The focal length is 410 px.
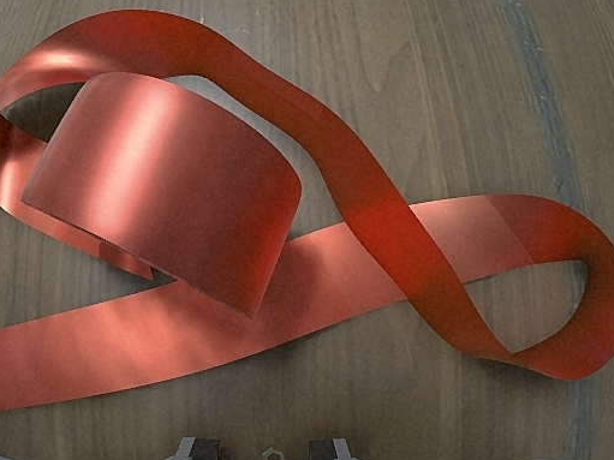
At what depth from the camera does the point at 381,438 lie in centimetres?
16.1

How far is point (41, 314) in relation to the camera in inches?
6.38

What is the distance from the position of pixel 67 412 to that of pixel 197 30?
18.3 cm

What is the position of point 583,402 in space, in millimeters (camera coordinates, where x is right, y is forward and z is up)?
(143, 168, -89)

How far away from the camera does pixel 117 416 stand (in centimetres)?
15.6

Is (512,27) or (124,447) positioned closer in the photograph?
(124,447)

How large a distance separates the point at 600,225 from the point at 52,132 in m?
0.29

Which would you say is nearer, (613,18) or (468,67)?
(468,67)

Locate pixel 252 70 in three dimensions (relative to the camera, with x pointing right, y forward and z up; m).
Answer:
(-0.021, 0.159, 0.065)

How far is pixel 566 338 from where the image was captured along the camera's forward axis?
0.17m

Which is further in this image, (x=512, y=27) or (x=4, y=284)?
(x=512, y=27)

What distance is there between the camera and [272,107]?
0.572 feet

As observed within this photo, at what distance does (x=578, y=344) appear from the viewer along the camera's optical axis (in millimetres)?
155

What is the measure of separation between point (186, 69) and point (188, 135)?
0.11 meters

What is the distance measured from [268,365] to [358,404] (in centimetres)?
4.2

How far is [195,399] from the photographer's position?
0.16 metres

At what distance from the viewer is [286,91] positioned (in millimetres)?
157

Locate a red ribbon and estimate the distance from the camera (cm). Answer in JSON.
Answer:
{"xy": [95, 195], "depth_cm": 8.8}
